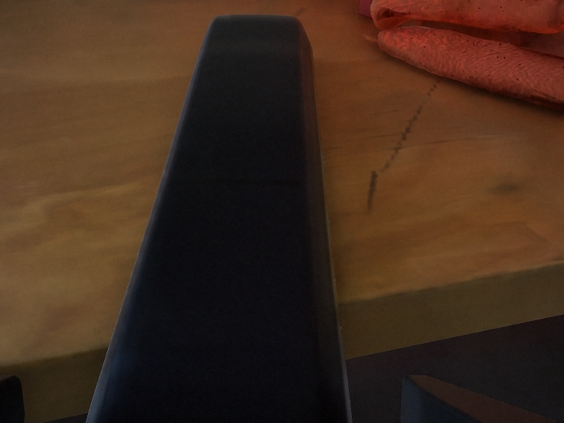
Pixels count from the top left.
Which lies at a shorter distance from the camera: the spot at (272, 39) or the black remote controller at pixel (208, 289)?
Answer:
The black remote controller at pixel (208, 289) is nearer the lens.
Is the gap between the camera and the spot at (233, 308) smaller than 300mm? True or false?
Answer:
true
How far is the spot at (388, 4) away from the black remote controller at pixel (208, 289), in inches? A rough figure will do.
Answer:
The distance is about 8in.
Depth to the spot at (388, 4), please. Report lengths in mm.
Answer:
I'd estimate 266mm.
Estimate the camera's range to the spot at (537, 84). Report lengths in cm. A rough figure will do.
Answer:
Depth: 23cm.
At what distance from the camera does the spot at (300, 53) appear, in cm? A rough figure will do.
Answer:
It's 21cm away.
